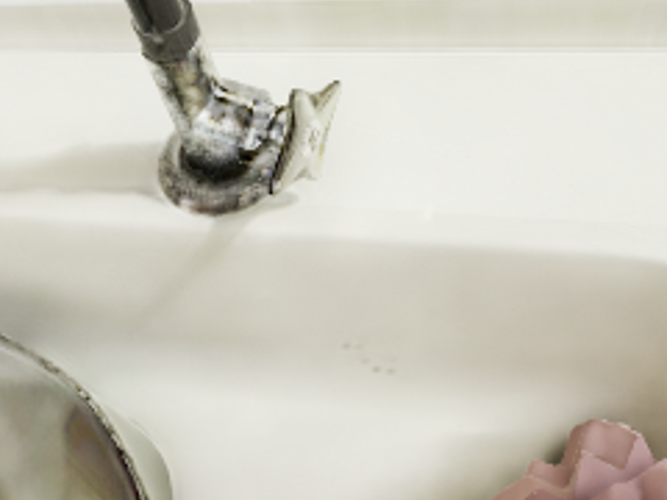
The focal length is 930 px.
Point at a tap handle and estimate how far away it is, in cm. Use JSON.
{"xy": [295, 151], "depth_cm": 32.3}
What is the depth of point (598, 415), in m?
0.37
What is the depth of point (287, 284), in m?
0.38
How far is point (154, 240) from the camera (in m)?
0.38
